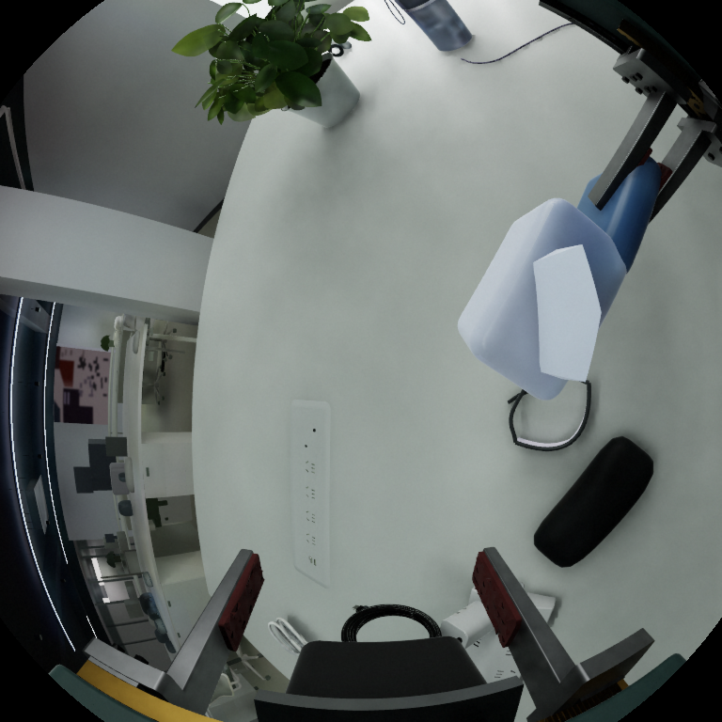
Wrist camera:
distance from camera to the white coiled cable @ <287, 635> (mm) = 409
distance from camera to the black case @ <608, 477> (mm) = 174
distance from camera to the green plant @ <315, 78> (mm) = 414
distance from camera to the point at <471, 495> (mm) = 284
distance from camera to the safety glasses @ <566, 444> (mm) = 210
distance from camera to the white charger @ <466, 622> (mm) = 199
